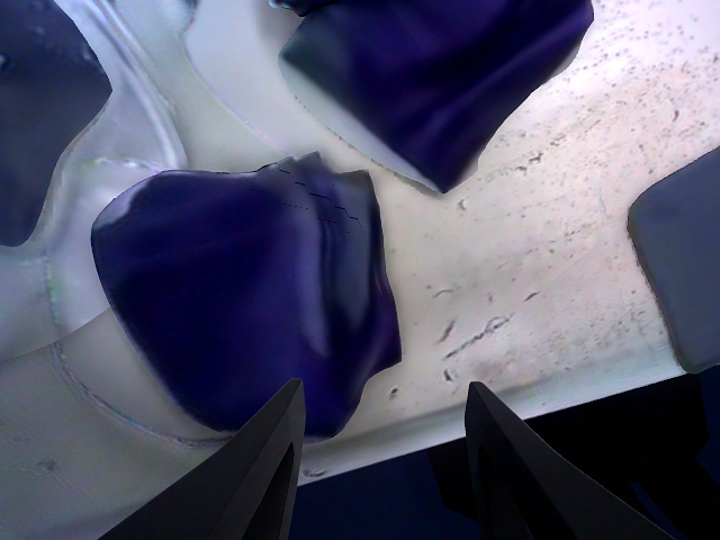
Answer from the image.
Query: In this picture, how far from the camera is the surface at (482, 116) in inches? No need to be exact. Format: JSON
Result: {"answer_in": 11}
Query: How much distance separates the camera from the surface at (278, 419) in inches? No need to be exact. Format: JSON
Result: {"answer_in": 3}
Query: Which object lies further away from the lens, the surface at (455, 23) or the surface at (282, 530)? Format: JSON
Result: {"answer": "surface at (455, 23)"}
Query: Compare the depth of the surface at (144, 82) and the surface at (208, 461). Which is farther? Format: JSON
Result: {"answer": "surface at (144, 82)"}
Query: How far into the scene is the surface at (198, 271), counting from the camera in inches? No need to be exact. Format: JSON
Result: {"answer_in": 11}
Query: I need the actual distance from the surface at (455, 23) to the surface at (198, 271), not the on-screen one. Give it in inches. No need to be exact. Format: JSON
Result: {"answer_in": 9}
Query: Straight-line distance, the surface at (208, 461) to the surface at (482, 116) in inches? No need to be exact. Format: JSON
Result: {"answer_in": 11}
